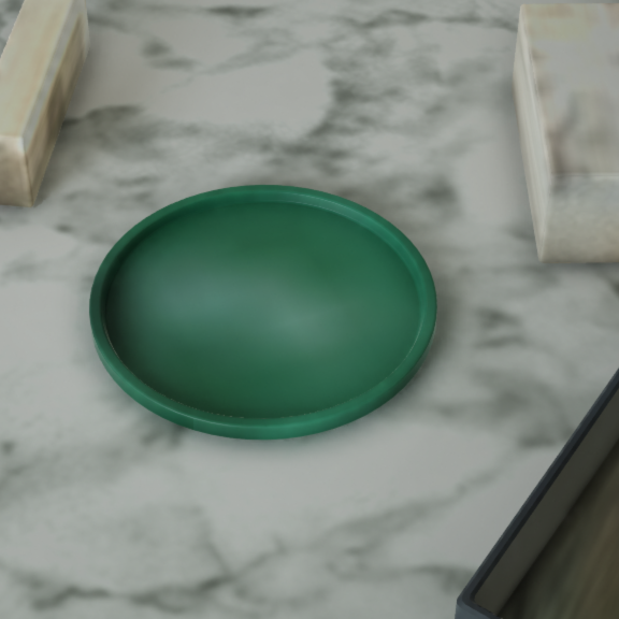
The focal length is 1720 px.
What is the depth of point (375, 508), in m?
0.393
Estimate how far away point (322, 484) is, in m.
0.399
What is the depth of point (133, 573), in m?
0.381
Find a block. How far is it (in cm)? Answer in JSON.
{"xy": [17, 144], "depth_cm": 45.3}
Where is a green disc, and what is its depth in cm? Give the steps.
Position in the image: (330, 273)
Endpoints: (89, 312), (437, 312)
Apparent span = 437 − 89 = 348 px
Real span ≈ 8.7 cm
Distance from the camera = focal length × real span / apparent span = 1720 × 8.7 / 348 = 43.0 cm
